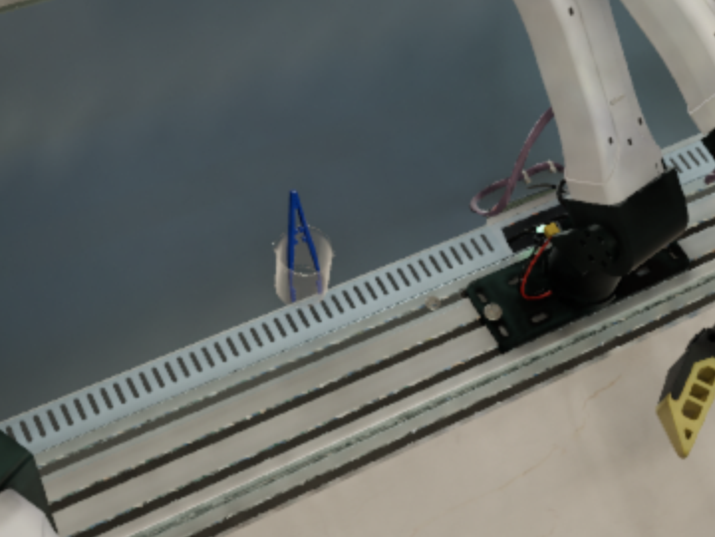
<question>Depth reading at the point at 356,386?</question>
<answer>966 millimetres</answer>
<question>How far into the scene is the point at 630,418, counting from the camera?</question>
<answer>973 millimetres</answer>
<question>Estimate how far from the lens the point at 435,400 is.</question>
<answer>973 millimetres</answer>
<question>So how far away from us is the point at 578,345 in this picture?</question>
<answer>1022 millimetres</answer>
<question>Quick one: depth of the point at 666,187?</question>
<answer>911 millimetres</answer>
<question>does the camera sit more than 2000 millimetres from the point at 477,516
True or false?</question>
<answer>false</answer>
<question>I want to know how far the point at 316,442 is from the camera.</question>
<answer>938 millimetres</answer>
